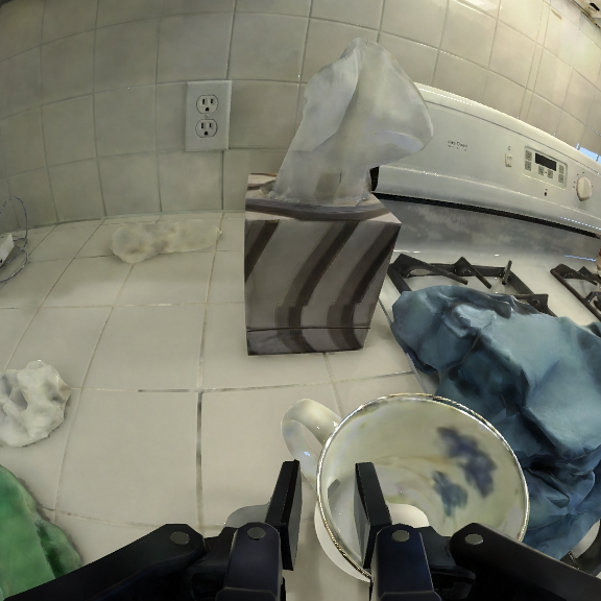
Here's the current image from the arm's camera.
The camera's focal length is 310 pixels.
Input: Tell me the horizontal and vertical moves to align the end effector with the tissue at (354, 104). [centimeters]
Output: 1.6 to the right and 19.0 up
Input: From the wrist camera's point of view, how high or low is the striped tissue box at (329, 251) relative to the gripper's aim, in centimeters?
Output: 9.9 up
Input: After going 21 cm forward, am I still short of point (458, 378)? (yes/no)
Output: No.
Input: Looking at this frame, how far are the fingertips from the white crumpled paper at (23, 399), in centimeters?
Output: 26.5
Input: Say the move that gets the fingers lined up with point (216, 373). [centimeters]
Output: 9.4 to the left and 0.2 up
Input: What's the forward offset of the tissue at (354, 104) from the fingertips along the tool axis, in centimeters?
Output: 7.3
Input: Left or right of the gripper: point (458, 378)?
Output: right
